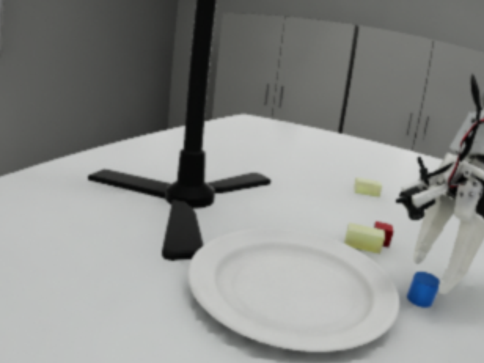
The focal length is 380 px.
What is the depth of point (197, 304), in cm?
27.7
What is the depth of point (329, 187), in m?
0.56
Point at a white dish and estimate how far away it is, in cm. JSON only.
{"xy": [266, 267], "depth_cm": 33.2}
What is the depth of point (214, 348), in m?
0.24
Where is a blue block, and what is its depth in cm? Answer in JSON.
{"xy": [418, 288], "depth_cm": 29.8}
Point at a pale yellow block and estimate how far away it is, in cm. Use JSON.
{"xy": [355, 231], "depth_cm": 38.1}
